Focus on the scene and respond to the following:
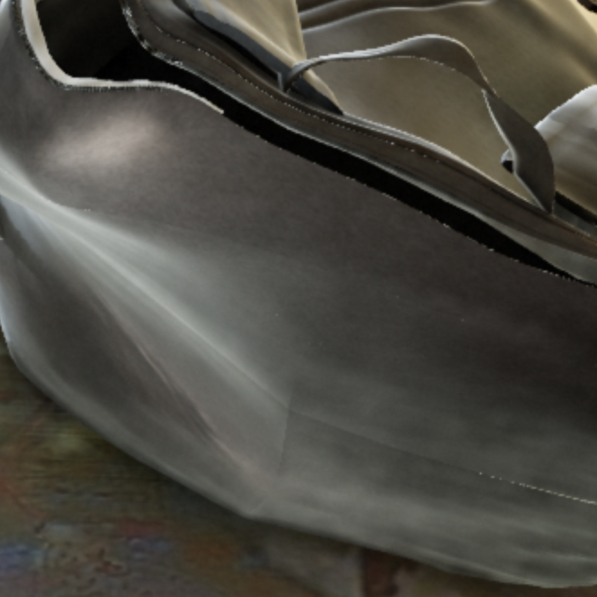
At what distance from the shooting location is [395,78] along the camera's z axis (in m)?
1.968

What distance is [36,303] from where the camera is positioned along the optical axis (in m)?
2.106

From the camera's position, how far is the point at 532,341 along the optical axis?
1.853 m

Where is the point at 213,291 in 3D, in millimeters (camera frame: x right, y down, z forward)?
(-32, -3, 1899)

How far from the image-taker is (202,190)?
1834 millimetres

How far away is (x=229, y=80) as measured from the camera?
1834 mm

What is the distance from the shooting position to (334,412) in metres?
1.962

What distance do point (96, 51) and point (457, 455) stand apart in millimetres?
347

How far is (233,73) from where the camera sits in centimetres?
183.5

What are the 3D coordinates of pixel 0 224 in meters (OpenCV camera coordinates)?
(-0.122, -0.030, 2.101)

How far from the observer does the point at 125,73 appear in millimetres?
2251

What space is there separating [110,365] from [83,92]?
276 millimetres
